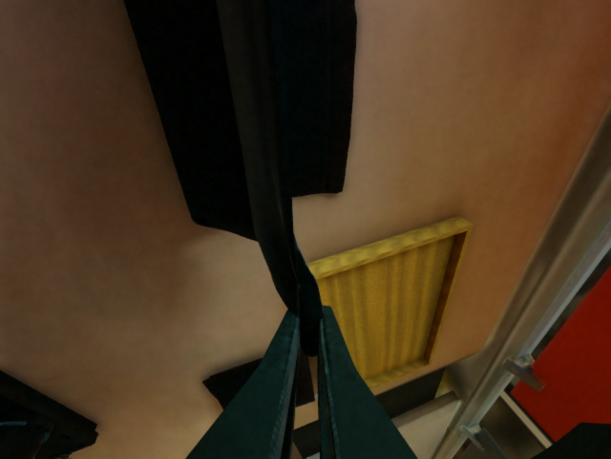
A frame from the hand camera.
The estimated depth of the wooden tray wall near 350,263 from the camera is 299mm.
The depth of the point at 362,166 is 261mm.
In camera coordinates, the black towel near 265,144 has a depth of 74mm.
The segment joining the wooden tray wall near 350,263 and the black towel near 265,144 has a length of 246mm.
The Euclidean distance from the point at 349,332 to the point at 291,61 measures 393mm.
